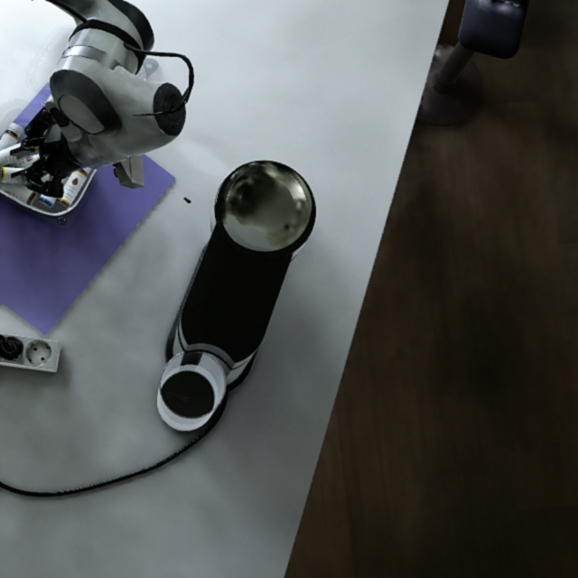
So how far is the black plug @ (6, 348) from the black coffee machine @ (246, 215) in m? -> about 0.43 m
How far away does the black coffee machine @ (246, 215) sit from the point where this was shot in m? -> about 1.70 m
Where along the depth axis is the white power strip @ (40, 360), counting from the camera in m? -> about 1.91 m
